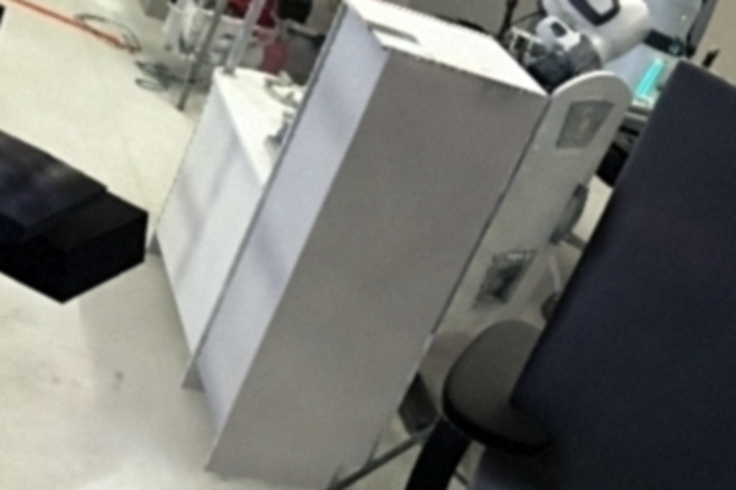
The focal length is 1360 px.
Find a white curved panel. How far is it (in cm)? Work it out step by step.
Pixel: (539, 206)
Opposite edges: (480, 325), (607, 72)
Apparent span = sqrt((607 - 480)**2 + (325 - 72)**2) = 283 px
Physical span ~ 51.3 cm
Depth = focal length * physical span / apparent span = 1360 * 51.3 / 283 = 246.5 cm
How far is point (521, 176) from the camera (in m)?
2.249
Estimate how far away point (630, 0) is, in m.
2.375
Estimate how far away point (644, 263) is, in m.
1.293
